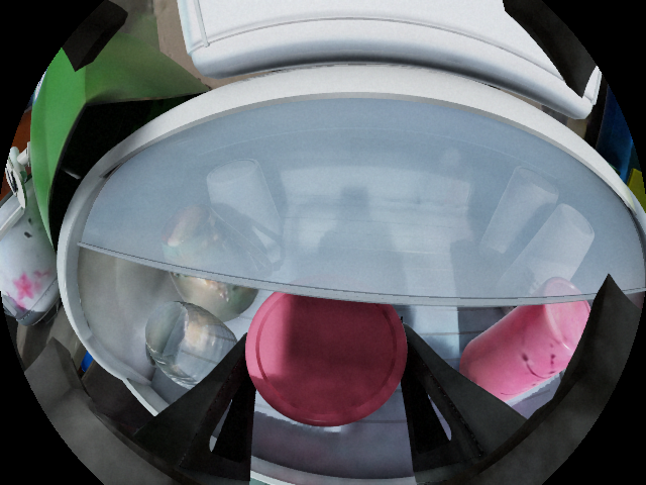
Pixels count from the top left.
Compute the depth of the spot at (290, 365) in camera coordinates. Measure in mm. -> 70
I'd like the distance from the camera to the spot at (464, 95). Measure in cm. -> 7.3
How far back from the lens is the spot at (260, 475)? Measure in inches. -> 3.4
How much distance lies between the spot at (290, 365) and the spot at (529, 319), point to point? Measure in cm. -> 14.4
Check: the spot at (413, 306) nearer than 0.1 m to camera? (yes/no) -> No.
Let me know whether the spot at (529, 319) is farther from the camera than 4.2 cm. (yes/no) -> Yes.
